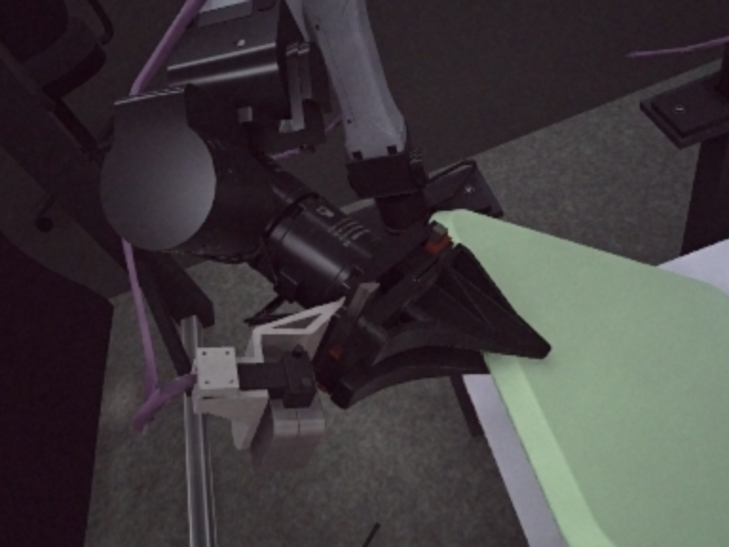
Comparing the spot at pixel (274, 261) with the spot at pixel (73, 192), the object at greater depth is the spot at pixel (73, 192).
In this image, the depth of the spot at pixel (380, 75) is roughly 24 inches.
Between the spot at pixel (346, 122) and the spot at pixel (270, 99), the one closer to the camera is the spot at pixel (270, 99).
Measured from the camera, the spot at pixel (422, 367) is 13 inches away.
